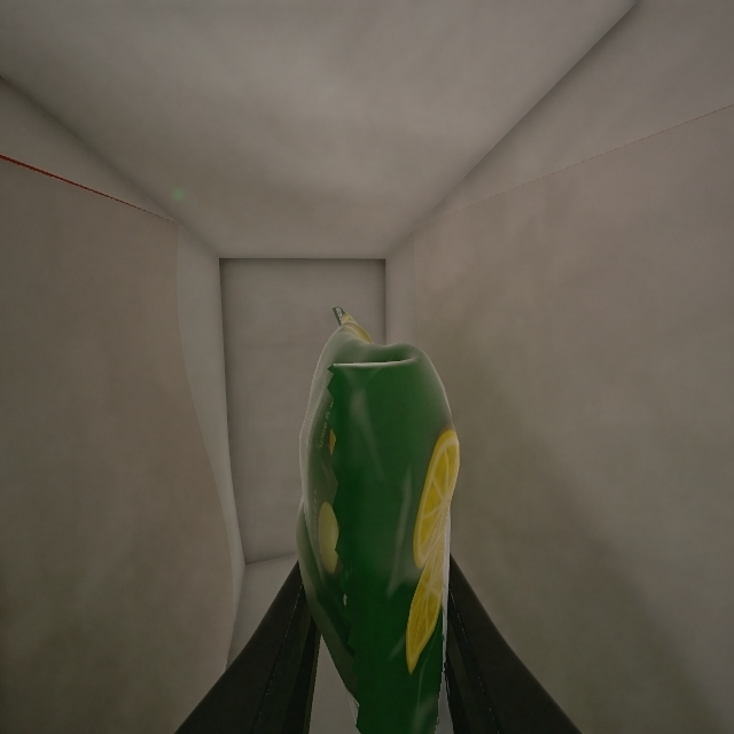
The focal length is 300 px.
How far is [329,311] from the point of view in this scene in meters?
0.20

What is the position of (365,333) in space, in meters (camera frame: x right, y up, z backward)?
(-0.001, 0.013, -0.114)

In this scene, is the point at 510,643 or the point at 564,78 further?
the point at 510,643

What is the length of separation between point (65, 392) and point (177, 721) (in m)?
0.11

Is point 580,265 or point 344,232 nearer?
point 580,265

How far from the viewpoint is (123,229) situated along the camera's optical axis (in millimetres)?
100

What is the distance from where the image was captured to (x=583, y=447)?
7.5 centimetres

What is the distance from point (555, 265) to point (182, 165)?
0.348 feet

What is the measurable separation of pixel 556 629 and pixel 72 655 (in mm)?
122

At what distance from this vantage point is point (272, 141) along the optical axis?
0.07 metres

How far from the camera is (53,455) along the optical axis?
0.238ft

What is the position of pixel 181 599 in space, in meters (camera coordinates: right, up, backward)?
(-0.064, -0.080, -0.104)

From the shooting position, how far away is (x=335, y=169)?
0.09 meters

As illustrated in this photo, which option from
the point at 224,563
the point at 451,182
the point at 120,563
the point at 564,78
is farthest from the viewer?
the point at 224,563

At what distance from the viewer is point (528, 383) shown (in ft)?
0.29

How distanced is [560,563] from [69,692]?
0.12 metres

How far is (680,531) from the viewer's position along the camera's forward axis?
5.8 centimetres
